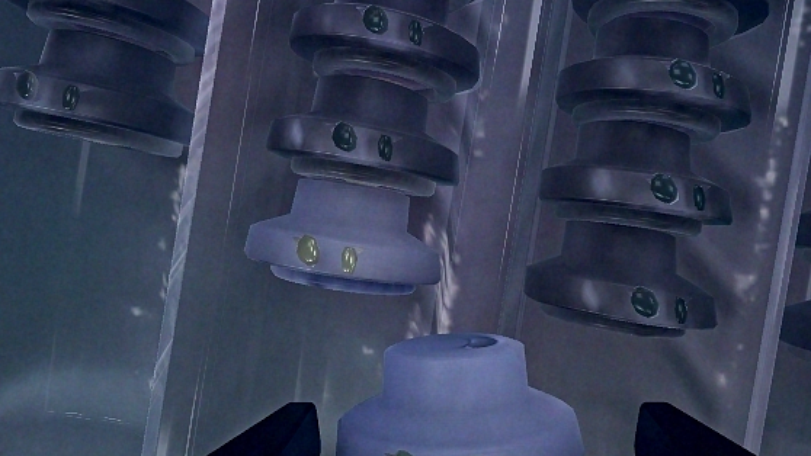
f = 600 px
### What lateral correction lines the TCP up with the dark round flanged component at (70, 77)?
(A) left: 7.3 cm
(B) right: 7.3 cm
(A)

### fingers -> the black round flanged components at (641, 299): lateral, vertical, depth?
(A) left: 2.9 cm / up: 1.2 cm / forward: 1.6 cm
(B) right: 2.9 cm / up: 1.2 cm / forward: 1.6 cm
(B)

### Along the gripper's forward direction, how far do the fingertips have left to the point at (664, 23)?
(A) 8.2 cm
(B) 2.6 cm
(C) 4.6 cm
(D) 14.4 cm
(C)

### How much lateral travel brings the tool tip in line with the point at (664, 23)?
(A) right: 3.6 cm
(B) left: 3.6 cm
(A)

